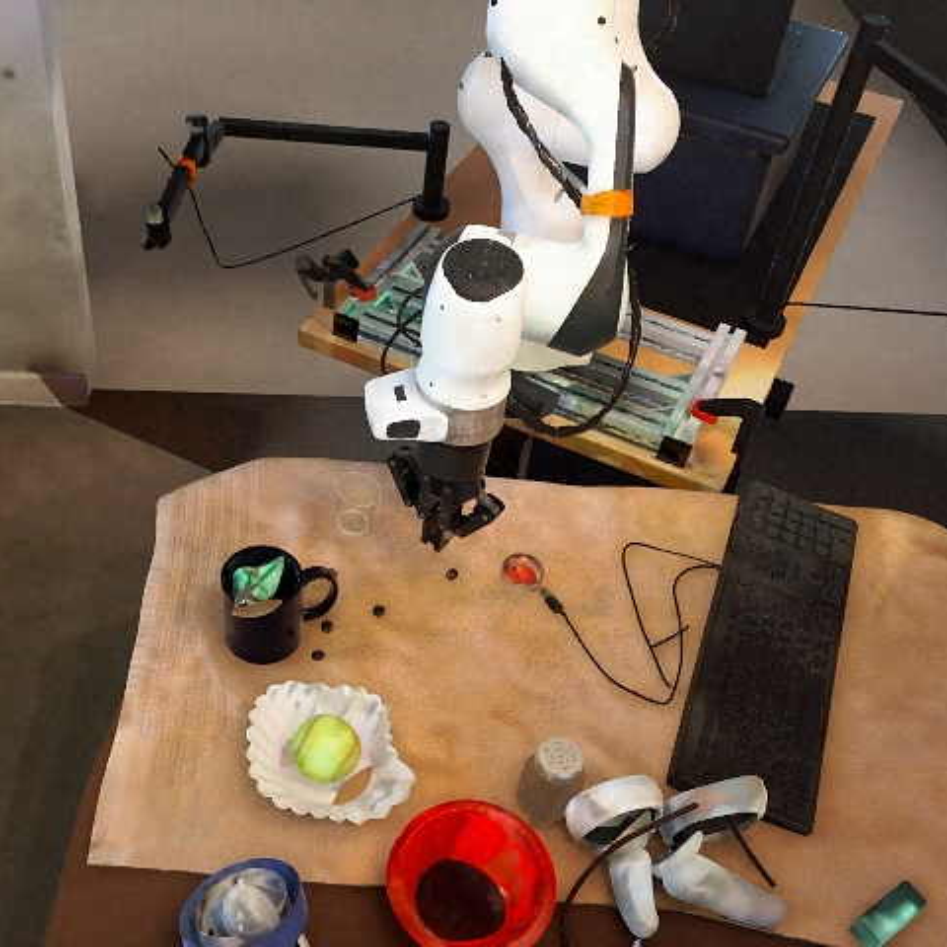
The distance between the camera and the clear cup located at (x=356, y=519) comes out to 52.2in.
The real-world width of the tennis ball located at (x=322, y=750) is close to 2.5in.
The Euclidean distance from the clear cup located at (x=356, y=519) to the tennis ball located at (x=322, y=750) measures 12.2in.
